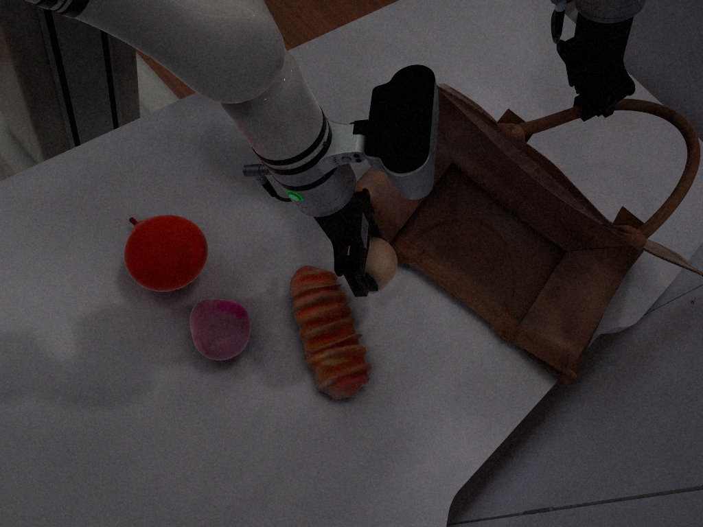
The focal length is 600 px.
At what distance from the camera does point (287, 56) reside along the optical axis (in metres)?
0.387

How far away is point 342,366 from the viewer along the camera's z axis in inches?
25.14

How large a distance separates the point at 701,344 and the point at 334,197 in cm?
36.9

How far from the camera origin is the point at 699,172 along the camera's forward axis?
0.977 meters

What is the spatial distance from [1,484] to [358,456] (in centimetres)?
33.3

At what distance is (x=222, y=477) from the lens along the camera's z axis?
587 millimetres

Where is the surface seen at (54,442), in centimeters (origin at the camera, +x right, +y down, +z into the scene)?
(-27.8, 16.8, 56.3)

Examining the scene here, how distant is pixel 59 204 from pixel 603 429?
2.004 ft

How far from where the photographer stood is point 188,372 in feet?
2.044

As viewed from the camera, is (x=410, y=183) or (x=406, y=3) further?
(x=406, y=3)

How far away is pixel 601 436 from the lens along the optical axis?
549 mm

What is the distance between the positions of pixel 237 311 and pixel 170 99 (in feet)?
2.735

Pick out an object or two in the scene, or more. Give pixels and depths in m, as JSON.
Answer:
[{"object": "brown handbag", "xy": [489, 214], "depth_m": 0.818}, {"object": "pink toy fruit", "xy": [224, 324], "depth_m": 0.599}, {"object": "red orange toy fruit", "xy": [179, 252], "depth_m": 0.598}]

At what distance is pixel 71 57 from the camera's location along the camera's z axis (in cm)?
89.1

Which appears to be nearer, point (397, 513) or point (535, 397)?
point (397, 513)

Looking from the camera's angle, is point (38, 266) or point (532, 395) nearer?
point (38, 266)

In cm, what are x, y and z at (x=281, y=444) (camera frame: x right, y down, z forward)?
(-7.1, 18.6, 61.6)

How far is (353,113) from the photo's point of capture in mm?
839
